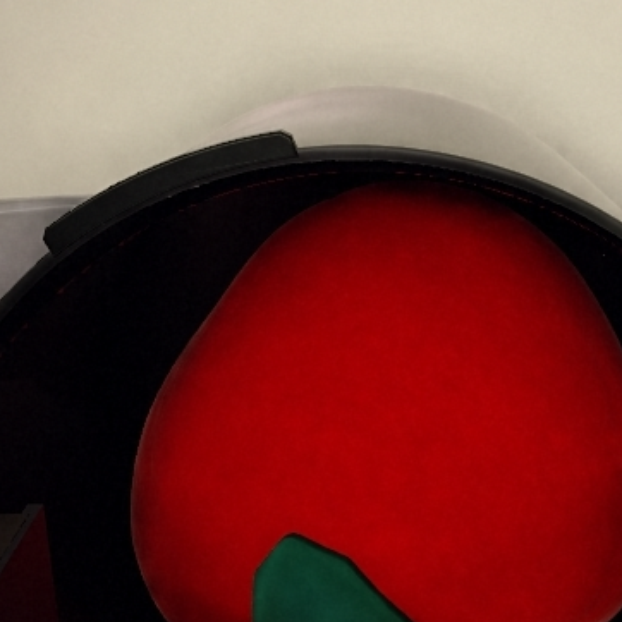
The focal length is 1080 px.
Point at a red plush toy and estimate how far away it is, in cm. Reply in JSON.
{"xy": [339, 492], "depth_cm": 13.7}
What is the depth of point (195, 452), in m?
0.149
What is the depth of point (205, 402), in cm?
15.0
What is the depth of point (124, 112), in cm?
21.4
